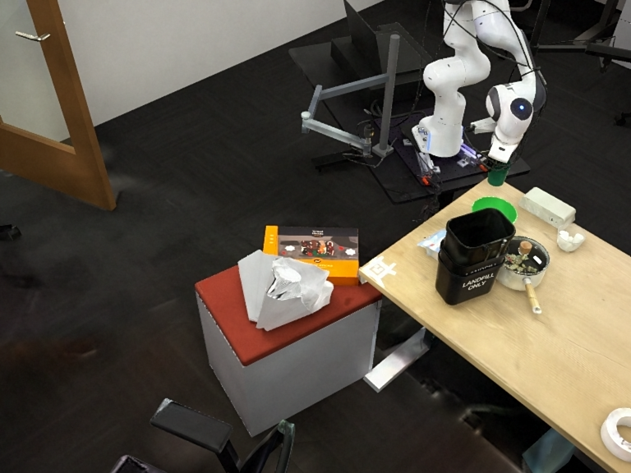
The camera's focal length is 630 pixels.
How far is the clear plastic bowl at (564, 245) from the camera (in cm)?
222.8
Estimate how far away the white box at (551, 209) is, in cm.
215.3
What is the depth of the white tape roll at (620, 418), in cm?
159.5
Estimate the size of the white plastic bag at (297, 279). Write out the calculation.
Physical span ≈ 30.2 cm
Edges: (244, 296), (326, 270)
Span in the image = √((326 − 244)² + (296 − 270)²) = 86 px
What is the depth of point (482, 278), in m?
1.93
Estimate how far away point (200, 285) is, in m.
2.31
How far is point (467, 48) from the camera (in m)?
2.20
